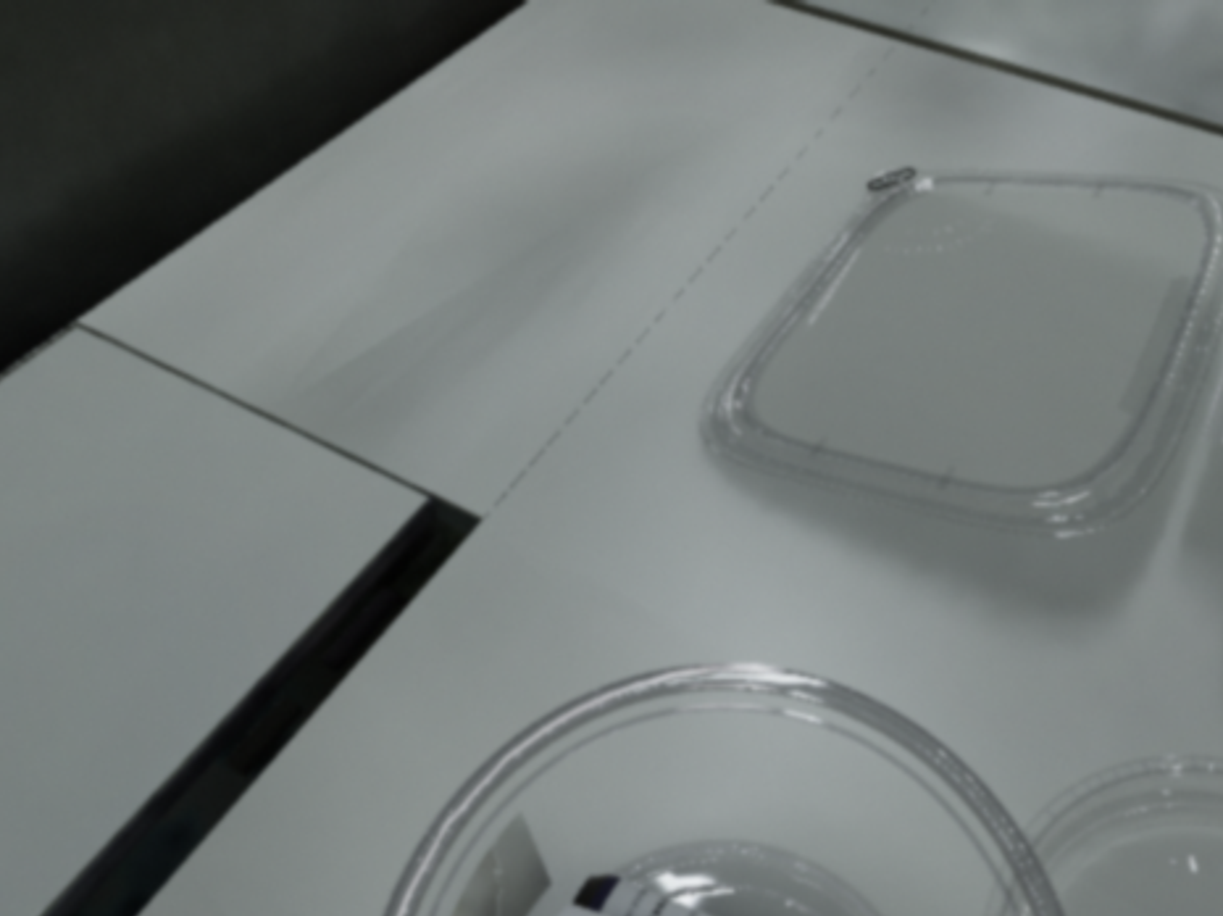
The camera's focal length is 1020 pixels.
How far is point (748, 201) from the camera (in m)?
0.413
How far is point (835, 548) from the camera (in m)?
0.307
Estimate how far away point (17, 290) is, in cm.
36.4
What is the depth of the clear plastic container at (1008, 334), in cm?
34.7
